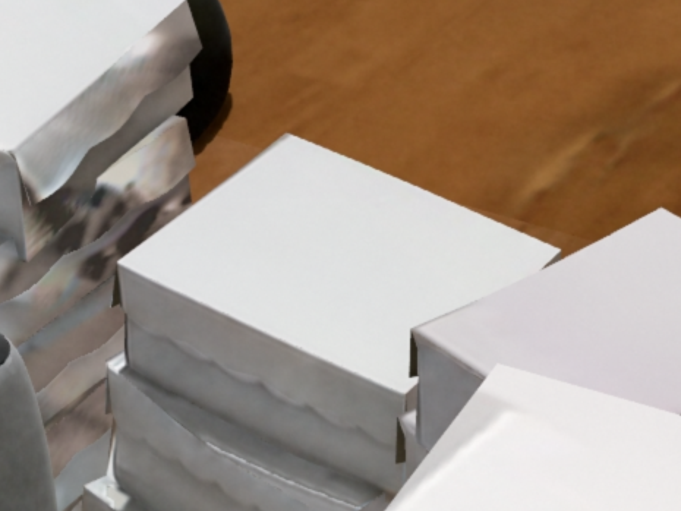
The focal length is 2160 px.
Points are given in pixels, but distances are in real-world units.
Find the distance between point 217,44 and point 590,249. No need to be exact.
about 38 inches
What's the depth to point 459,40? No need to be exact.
about 84 inches
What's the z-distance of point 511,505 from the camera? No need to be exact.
about 27 inches
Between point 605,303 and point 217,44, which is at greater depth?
point 217,44
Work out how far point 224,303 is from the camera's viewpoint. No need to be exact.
about 45 inches
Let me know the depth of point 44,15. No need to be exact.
about 49 inches
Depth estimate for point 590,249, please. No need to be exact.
about 41 inches
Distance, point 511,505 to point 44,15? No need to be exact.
about 25 inches
